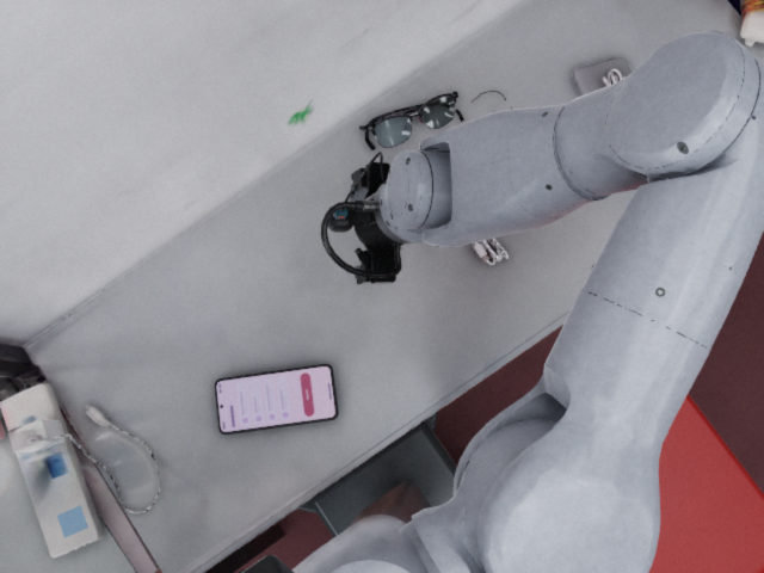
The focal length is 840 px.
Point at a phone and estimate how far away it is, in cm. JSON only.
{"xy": [244, 411], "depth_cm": 108.5}
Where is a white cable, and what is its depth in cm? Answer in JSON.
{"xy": [96, 417], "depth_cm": 110.1}
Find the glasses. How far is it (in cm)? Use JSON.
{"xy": [436, 111], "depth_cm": 112.3}
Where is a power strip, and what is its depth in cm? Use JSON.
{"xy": [62, 494], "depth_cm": 106.9}
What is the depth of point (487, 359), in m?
1.084
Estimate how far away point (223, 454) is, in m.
1.090
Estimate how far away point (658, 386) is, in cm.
52.5
